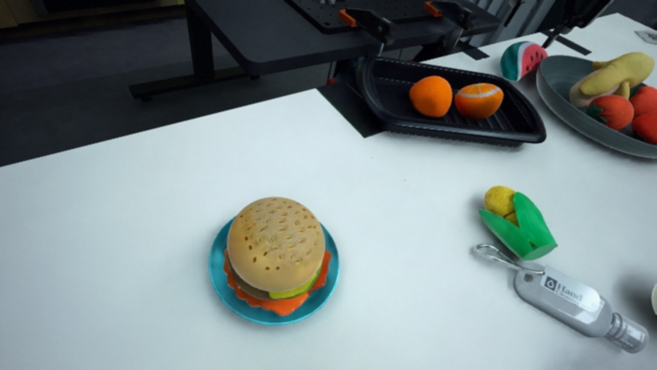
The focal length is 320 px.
How much farther off is the yellow toy banana at (630, 75) than the surface at (39, 179) in inches? Digits only.
=> 8.6
distance from camera to the orange toy fruit at (488, 98) in inches? Digits only.
=> 16.1
Give me the range from the camera to the surface at (106, 118). Give it in inches. Digits only.
=> 53.1
Which of the toy hamburger at (287, 259) and the yellow green toy food at (503, 209) is the camera farther from?
=> yellow green toy food
